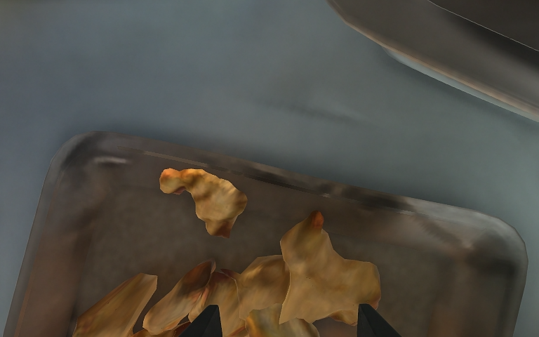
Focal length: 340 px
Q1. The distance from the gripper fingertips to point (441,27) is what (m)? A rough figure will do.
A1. The gap is 0.10 meters.

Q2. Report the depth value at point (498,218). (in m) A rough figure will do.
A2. I'd estimate 0.16 meters.

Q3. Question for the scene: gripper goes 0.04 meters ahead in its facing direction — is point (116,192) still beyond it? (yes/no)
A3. yes

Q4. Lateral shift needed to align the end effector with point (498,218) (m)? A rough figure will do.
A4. About 0.10 meters to the right.

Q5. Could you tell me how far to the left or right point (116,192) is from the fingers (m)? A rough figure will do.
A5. Should be 0.10 meters to the left.

